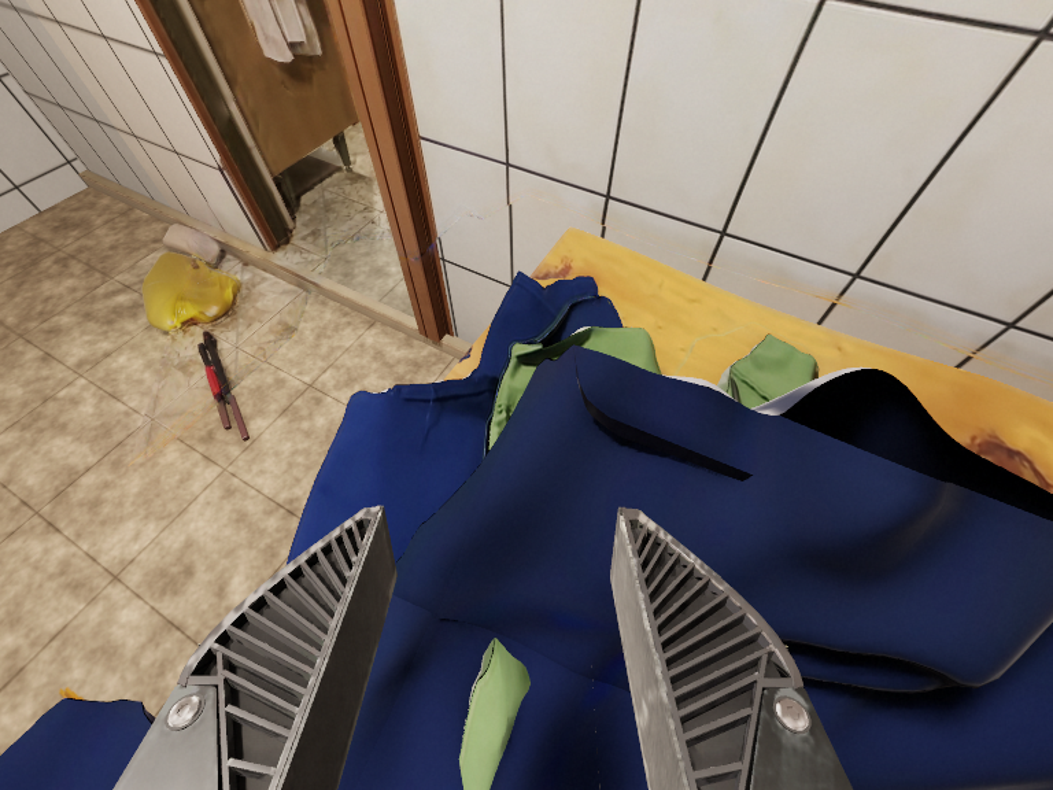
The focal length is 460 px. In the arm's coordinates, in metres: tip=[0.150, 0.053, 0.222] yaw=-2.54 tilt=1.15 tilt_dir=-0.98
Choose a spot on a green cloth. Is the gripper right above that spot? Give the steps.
Green cloth: at (481, 744)
Where the gripper would land: (513, 619)
Gap right in the image ≈ -0.014 m
Gap up in the image ≈ -0.056 m
Image right, in the arm's axes = (cos(yaw), sin(yaw)) = (cos(-2.54), sin(-2.54)) = (-0.824, -0.566)
Image up, in the arm's axes = (-sin(yaw), cos(yaw)) = (0.566, -0.824)
Move = gap right · image right + gap up · image up = -0.014 · (-0.824, -0.566) + (-0.056) · (0.566, -0.824) = (-0.020, 0.054) m
Goal = tip + move = (0.150, 0.053) + (-0.020, 0.054) = (0.130, 0.107) m
Length of the move = √((-0.020)² + 0.054²) = 0.058 m
Lined up (within 0.02 m)? 0.058 ≥ 0.02, so no
